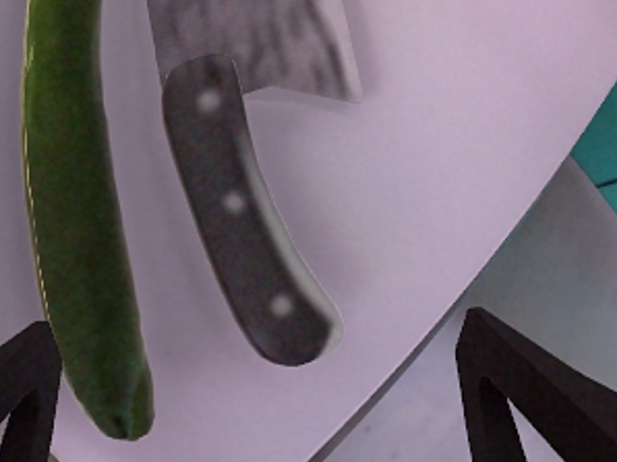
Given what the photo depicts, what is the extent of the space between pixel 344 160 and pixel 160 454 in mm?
141

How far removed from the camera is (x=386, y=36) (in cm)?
24.6

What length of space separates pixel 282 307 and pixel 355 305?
0.145ft

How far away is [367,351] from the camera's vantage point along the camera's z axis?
8.73 inches

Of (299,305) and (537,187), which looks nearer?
(299,305)

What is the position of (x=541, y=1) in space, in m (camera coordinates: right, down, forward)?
(0.135, -0.128, 0.277)

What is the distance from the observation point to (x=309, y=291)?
193 millimetres

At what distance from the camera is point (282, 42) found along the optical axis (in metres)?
0.219

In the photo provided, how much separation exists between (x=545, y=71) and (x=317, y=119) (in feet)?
0.439

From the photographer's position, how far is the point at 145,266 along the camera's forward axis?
8.07 inches

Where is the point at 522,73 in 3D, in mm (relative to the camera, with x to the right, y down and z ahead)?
(112, -80, 264)

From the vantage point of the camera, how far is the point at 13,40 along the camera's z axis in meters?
0.203

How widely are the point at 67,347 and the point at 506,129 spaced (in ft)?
0.706

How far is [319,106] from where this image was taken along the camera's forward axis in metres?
0.232

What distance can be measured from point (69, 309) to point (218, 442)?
3.17 inches

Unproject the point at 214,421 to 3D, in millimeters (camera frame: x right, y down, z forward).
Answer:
(-35, 74, 203)

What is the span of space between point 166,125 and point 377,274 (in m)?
0.104

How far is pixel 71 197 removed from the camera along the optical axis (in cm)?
16.9

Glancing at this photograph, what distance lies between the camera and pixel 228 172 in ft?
0.631
